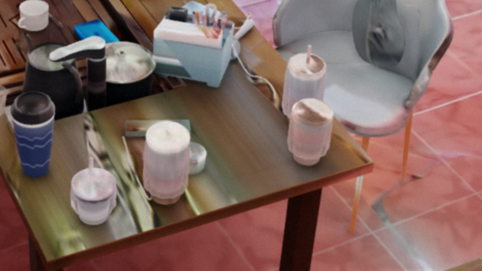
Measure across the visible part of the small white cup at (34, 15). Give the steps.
True size: about 7.4 cm
Opposite edges: (19, 15), (48, 15)
Size in pixels = 48 - 19 = 29 px
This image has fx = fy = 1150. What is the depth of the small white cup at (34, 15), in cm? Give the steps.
Distance from the camera = focal length * true size / size in pixels = 1150 * 7.4 / 29 = 293.4 cm
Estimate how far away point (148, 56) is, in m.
2.793
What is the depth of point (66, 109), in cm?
270.5
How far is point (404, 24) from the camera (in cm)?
345.4
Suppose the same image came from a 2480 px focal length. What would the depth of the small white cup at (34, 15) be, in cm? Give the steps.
Distance from the camera = focal length * true size / size in pixels = 2480 * 7.4 / 29 = 632.8 cm
